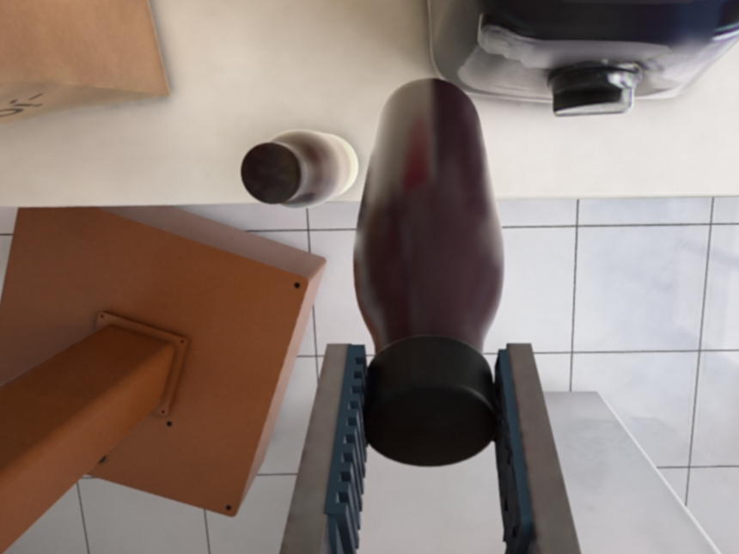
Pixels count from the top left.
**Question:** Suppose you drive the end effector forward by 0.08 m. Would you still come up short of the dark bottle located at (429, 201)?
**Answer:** No.

